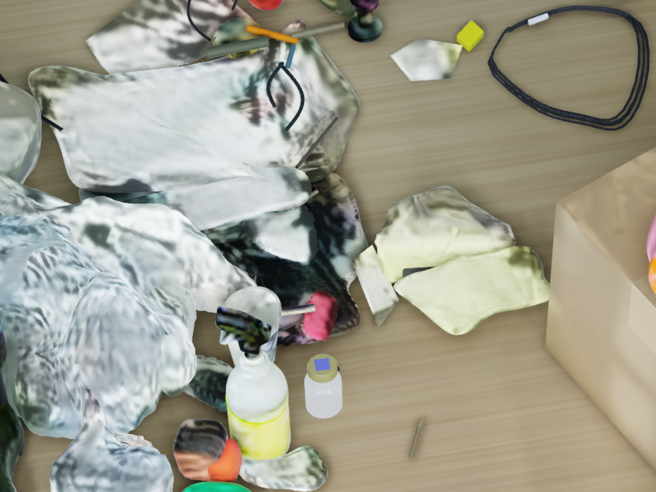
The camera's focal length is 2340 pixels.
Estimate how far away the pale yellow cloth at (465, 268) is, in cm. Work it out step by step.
True span ≈ 19.4 cm
Edge pixels: (388, 206), (515, 309)
Span in pixels = √((515 − 388)² + (309 − 206)²) = 164 px
Depth = focal length × true span ÷ span in pixels = 2340 × 19.4 ÷ 164 = 276.8 cm
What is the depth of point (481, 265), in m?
2.72
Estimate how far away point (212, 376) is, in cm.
267.7
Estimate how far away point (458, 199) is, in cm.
280.5
